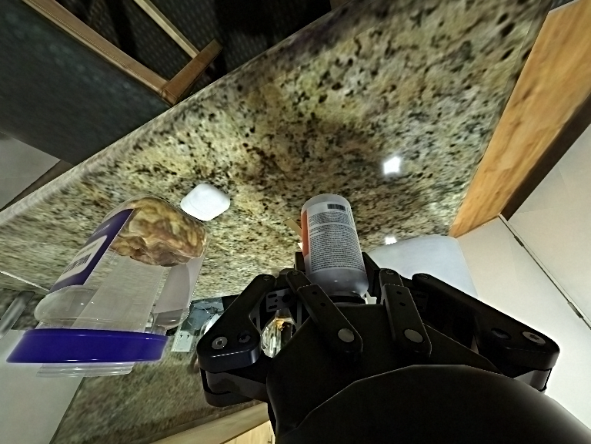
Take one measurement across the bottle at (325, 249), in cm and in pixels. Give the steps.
True size: about 4.7 cm
Edge pixels: (303, 255), (359, 242)
Apparent size = sqrt((359 - 303)^2 + (255 - 242)^2) = 57 px
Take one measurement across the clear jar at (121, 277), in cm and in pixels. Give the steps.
True size: about 13.9 cm
Edge pixels: (81, 247), (181, 323)
Apparent size = sqrt((181 - 81)^2 + (323 - 247)^2) = 126 px
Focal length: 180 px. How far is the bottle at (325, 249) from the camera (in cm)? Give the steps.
Distance = focal length * true size / apparent size = 180 * 4.7 / 57 = 14.8 cm
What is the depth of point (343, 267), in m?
0.13
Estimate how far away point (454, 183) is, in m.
0.23
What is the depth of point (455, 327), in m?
0.10
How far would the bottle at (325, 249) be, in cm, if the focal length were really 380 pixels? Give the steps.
Distance = focal length * true size / apparent size = 380 * 4.7 / 57 = 31.3 cm
